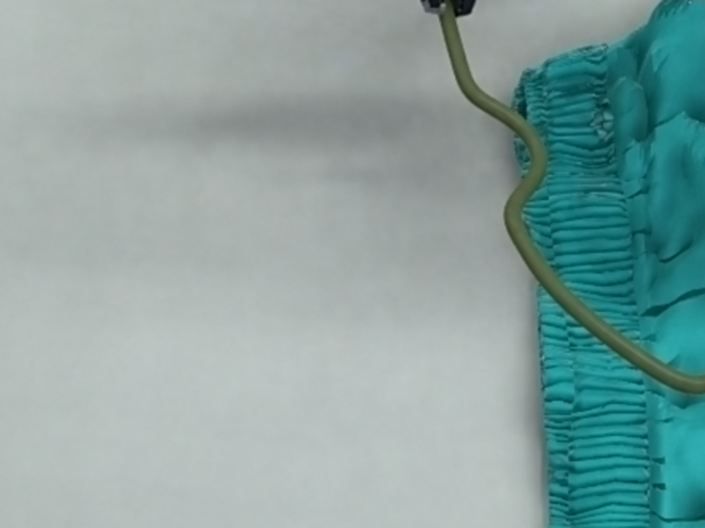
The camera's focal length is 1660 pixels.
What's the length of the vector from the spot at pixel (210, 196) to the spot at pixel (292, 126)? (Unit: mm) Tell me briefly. 37 millimetres or so.
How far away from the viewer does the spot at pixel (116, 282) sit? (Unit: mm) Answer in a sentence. The spot at pixel (116, 282) sits about 553 millimetres away.
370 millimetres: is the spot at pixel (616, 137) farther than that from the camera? yes
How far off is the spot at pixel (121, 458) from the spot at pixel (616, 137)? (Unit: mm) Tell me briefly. Roughly 191 millimetres in a straight line.
